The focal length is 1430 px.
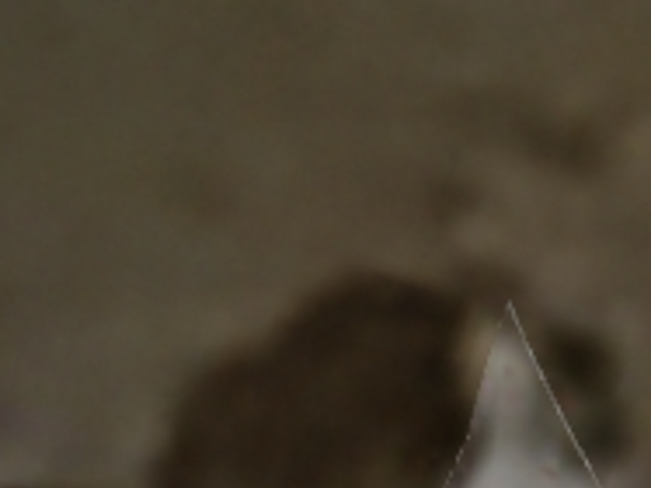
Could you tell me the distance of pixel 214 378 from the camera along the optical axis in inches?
4.85

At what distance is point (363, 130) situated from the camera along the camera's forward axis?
0.384 ft

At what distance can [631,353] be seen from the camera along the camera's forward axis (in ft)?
0.390

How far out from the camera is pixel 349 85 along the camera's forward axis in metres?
0.116

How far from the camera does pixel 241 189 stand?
119mm

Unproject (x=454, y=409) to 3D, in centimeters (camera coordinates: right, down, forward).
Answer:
(1.1, 1.4, 12.2)

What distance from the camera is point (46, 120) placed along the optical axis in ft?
0.392

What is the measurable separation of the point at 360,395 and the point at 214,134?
0.082ft

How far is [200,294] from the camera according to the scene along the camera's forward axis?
12.2 centimetres

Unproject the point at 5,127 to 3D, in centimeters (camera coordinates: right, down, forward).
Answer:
(-2.5, -0.9, 12.0)

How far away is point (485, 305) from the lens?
11.9 centimetres

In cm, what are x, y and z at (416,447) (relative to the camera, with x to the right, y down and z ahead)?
(0.8, 1.8, 12.3)

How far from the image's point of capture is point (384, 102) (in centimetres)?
11.6
